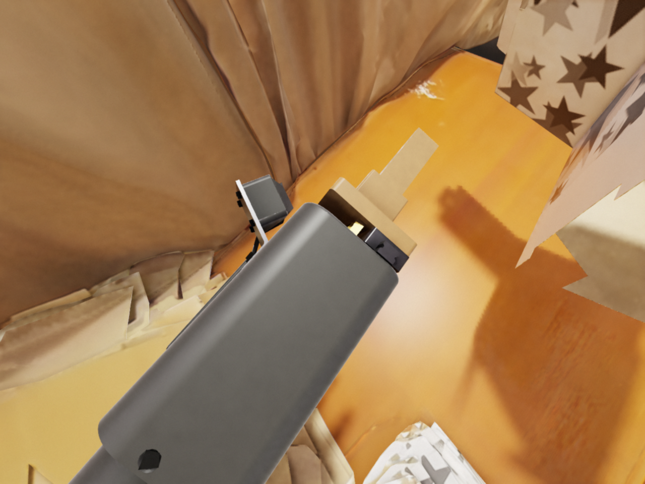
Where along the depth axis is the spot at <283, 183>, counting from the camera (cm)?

67.2 centimeters

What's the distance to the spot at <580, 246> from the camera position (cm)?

36.9 centimeters

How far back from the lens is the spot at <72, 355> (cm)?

46.3 centimeters

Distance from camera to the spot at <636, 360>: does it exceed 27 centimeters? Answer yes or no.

yes

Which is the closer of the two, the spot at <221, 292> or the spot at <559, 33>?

the spot at <221, 292>

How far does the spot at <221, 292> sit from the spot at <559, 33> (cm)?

43.7 centimeters

